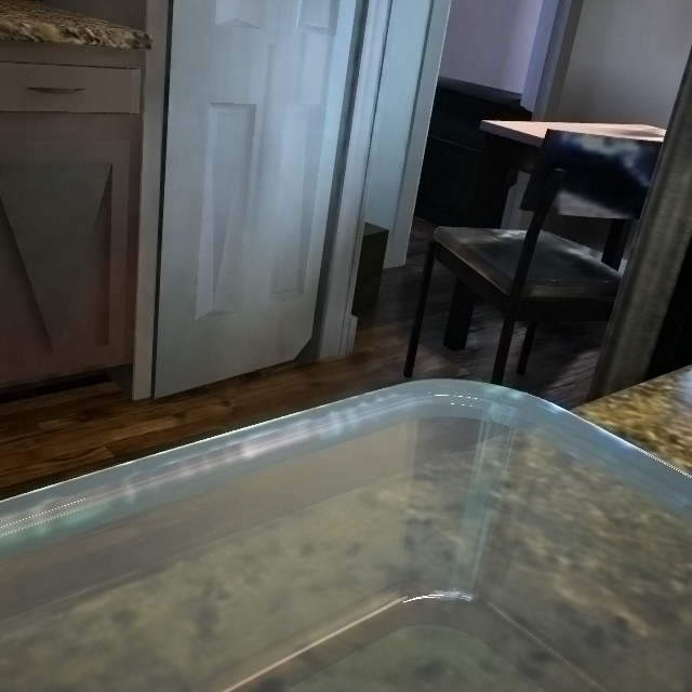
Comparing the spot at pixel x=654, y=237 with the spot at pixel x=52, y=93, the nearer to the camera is the spot at pixel x=654, y=237.
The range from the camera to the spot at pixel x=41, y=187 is 1.73 m.
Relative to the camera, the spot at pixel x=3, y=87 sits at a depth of 1.59 m.
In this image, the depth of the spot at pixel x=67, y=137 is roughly 1.73 m.
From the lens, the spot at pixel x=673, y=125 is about 0.55 m away.
